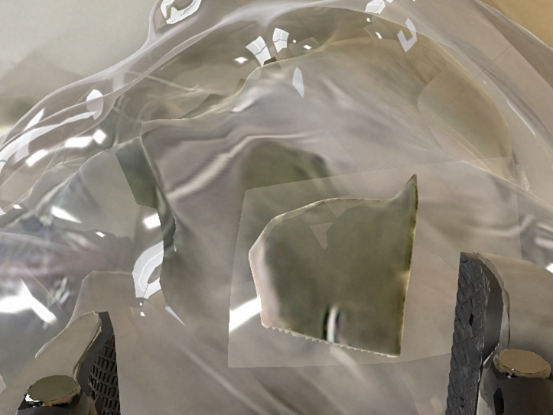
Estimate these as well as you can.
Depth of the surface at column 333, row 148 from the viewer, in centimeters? 24.1 cm
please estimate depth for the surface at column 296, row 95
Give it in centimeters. 25.0 cm
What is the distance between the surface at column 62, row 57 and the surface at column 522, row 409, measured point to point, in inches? 13.9 in
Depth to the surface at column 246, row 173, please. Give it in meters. 0.238 m
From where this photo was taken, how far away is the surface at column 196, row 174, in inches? 9.3 in
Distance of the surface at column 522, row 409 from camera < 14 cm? yes
